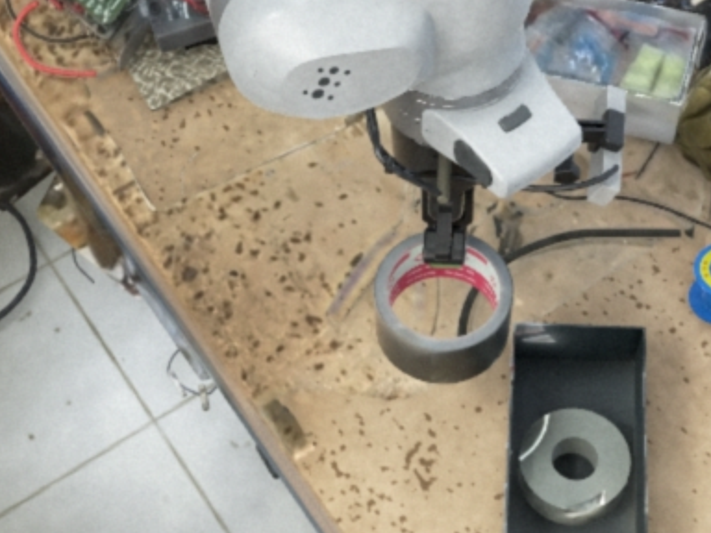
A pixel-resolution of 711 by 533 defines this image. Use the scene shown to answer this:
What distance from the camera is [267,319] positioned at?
1.15 m

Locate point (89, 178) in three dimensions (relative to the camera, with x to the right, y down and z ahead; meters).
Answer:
(-0.234, -0.078, 1.267)

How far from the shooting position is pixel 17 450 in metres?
1.97

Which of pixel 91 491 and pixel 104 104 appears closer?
pixel 104 104

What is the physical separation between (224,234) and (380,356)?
0.17 meters

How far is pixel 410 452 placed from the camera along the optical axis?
3.534ft

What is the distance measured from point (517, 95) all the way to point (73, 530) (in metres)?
1.25

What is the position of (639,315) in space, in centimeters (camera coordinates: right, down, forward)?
(22.5, 3.9, 112.7)

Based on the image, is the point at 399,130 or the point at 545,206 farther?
the point at 545,206

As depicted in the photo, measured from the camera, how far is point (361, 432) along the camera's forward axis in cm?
108.8

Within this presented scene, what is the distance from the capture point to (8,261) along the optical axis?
2.13 metres

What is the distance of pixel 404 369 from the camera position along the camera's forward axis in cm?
101.0

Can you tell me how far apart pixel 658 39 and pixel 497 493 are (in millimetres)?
416

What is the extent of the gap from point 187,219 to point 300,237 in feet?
0.32

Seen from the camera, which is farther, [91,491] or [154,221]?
[91,491]

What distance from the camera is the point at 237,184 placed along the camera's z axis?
121.6 cm

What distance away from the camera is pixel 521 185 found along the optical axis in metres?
0.83
